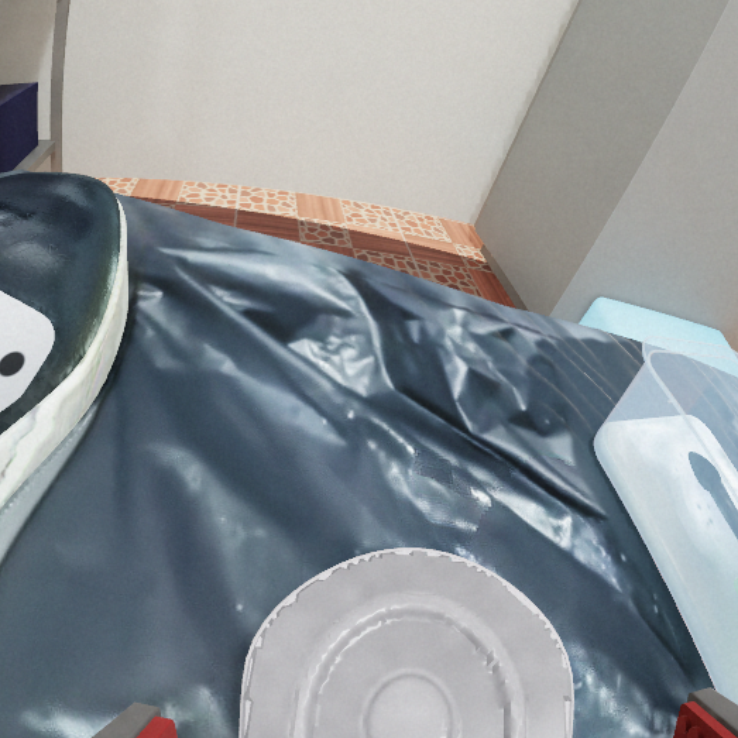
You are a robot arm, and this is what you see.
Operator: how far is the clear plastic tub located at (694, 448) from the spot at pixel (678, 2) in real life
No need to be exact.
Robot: The spot at pixel (678, 2) and the clear plastic tub located at (694, 448) sit about 95 cm from each other.
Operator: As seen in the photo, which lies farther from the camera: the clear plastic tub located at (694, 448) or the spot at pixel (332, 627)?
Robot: In this photo, of the clear plastic tub located at (694, 448) and the spot at pixel (332, 627), the more distant one is the clear plastic tub located at (694, 448).
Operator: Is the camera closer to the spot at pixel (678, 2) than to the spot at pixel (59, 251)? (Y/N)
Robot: N
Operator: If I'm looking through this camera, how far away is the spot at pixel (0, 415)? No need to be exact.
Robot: Looking through the camera, the spot at pixel (0, 415) is about 11 cm away.
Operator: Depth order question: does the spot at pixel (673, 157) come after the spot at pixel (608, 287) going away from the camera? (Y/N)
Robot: N
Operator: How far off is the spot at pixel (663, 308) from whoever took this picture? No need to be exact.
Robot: The camera is separated from the spot at pixel (663, 308) by 103 cm.
